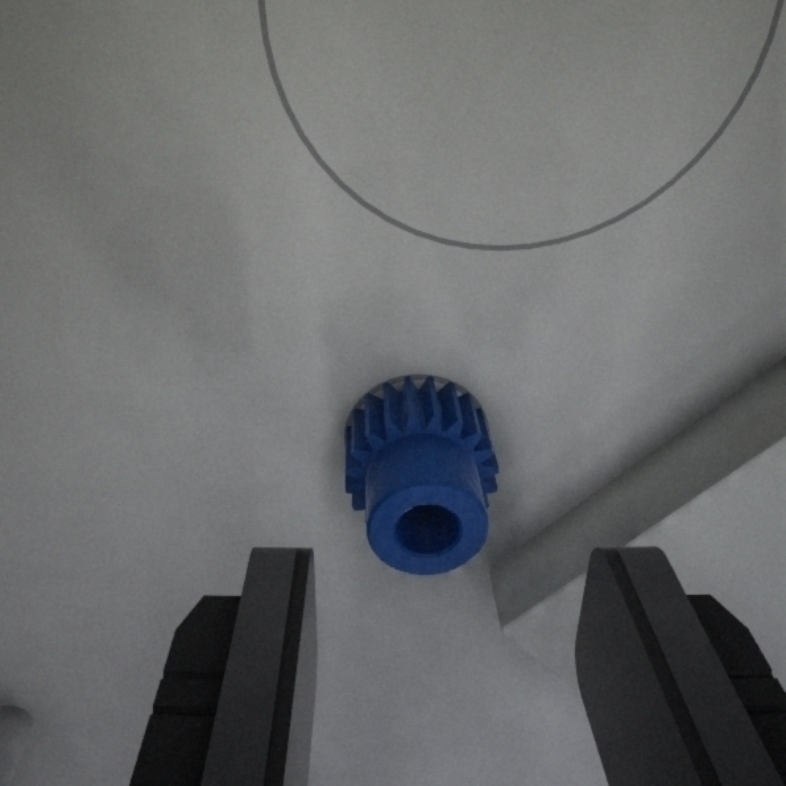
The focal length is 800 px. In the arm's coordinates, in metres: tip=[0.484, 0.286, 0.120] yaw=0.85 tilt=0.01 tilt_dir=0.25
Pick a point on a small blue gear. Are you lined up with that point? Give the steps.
Small blue gear: pixel (391, 472)
Going straight down, the gripper lands at: (427, 449)
Error right in the picture ≈ -0.007 m
Error up in the picture ≈ 0.009 m (as if seen from straight overhead; perspective puts the point's pixel below the landing spot)
Picture right, in the arm's axes = (cos(yaw), sin(yaw)) = (cos(0.85), sin(0.85)) = (0.660, 0.751)
Picture up, in the arm's axes = (-sin(yaw), cos(yaw)) = (-0.751, 0.660)
Move = error right · picture right + error up · picture up = -0.007 · (0.660, 0.751) + 0.009 · (-0.751, 0.660) = (-0.011, 0.001) m
New position = tip + move = (0.484, 0.286) + (-0.011, 0.001) = (0.473, 0.287) m
Distance to move = √((-0.011)² + 0.001²) = 0.011 m
Lined up (within 0.02 m)? 0.011 < 0.02, so yes
